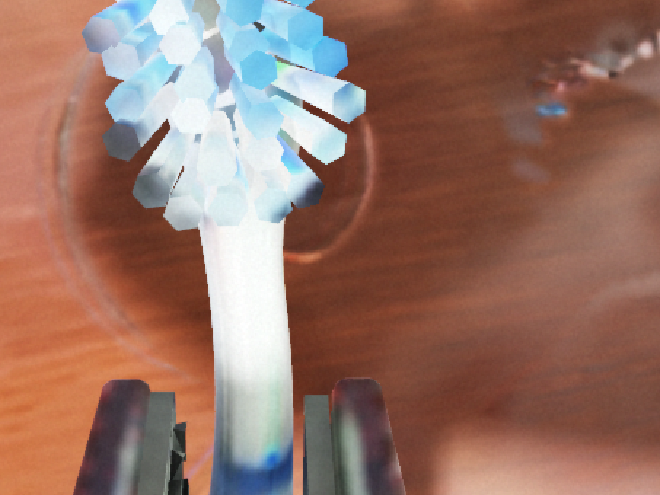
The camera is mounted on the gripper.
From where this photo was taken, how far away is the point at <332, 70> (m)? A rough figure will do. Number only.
0.09
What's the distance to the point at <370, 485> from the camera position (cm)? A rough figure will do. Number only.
10
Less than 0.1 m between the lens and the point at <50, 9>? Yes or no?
no
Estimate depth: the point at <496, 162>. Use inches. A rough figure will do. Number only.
9
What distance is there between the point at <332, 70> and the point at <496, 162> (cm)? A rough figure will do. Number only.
13
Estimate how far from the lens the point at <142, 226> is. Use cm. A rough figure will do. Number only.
23
